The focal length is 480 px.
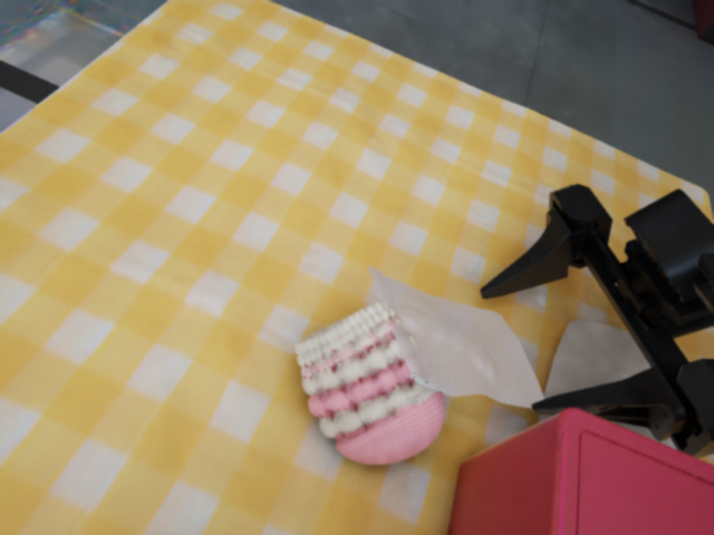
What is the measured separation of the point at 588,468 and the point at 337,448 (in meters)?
0.138

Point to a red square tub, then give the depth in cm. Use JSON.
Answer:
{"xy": [512, 496], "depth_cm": 22.3}

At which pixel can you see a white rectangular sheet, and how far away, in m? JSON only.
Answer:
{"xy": [442, 352], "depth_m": 0.283}

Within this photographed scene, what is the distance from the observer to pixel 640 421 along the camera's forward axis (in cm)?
30.1

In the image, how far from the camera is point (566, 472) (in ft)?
0.647

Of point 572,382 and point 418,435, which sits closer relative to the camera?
point 418,435

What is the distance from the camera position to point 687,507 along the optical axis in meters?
0.201

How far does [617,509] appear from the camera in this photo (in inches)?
7.59

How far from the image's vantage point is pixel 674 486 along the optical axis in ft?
0.671

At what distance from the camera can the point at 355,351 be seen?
0.903ft

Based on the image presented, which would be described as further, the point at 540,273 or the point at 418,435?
the point at 540,273

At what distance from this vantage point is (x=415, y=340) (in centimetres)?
28.0

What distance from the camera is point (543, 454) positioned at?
21.2 centimetres

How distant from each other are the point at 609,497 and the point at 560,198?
21.1 cm

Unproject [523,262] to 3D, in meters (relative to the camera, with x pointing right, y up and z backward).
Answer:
(0.121, 0.004, -0.346)

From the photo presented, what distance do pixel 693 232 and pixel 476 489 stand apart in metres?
0.178

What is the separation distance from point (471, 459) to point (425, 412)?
48 millimetres

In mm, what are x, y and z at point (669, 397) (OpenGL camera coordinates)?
(169, -70, -257)

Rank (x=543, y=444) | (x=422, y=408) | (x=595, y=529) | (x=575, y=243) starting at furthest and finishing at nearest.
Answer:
(x=575, y=243) → (x=422, y=408) → (x=543, y=444) → (x=595, y=529)
